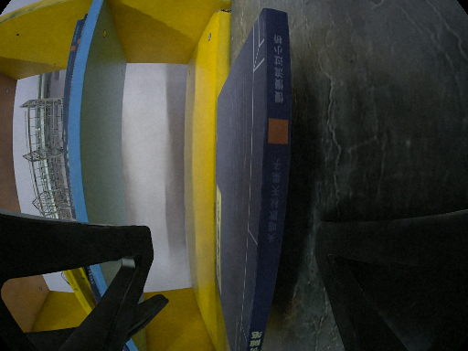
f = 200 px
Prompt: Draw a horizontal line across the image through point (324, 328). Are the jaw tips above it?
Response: yes

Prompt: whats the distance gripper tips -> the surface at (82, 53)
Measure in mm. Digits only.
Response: 191

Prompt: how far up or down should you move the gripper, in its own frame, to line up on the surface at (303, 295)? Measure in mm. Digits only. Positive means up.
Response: -36

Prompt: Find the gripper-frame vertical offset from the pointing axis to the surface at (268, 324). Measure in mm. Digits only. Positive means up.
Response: -88

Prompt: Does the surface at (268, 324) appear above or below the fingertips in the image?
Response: below

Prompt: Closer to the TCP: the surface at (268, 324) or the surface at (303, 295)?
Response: surface at (303, 295)

